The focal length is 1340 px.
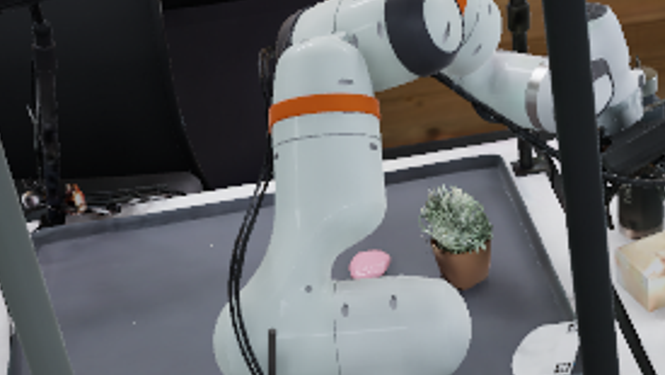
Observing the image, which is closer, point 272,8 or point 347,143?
point 347,143

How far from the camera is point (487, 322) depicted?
1.888 metres

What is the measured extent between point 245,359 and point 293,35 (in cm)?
37.9

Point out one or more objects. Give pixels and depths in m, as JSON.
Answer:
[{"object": "flat white paddle", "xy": [559, 354], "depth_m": 1.769}, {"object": "potted plant", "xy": [453, 257], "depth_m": 1.922}]

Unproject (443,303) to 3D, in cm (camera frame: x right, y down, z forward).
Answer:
(10.7, 11.2, 129.2)

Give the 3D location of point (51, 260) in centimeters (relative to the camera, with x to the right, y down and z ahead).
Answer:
(-45.5, 11.8, 220.0)

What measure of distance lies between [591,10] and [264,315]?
0.689 m

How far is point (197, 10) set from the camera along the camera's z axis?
328.8cm

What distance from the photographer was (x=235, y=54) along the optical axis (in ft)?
11.028

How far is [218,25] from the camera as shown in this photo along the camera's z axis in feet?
10.879

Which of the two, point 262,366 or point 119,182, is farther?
point 119,182

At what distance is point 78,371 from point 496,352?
598 mm

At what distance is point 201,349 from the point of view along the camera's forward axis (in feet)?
6.338

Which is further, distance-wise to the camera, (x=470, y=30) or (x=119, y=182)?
(x=119, y=182)

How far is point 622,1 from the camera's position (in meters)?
3.745

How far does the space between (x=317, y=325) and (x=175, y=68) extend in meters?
2.156

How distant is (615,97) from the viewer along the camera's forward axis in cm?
177.6

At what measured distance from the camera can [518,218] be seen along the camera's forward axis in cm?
210.6
